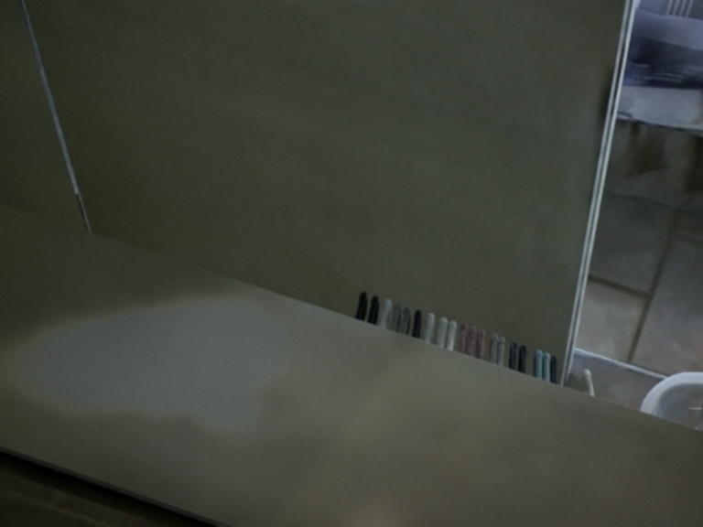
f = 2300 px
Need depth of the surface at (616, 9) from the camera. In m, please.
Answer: Close to 2.94m.
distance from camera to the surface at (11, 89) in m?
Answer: Maybe 3.80m.
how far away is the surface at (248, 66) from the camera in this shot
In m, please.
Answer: Somewhere near 3.43m.
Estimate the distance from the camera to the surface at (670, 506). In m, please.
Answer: 2.81m.
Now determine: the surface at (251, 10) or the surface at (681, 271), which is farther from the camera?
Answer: The surface at (681, 271) sits farther back.
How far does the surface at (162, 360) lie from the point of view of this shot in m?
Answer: I'd estimate 2.90m.
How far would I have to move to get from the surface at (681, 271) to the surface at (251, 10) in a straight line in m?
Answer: roughly 1.73m
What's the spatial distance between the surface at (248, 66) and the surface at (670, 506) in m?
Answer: Estimated: 1.02m.
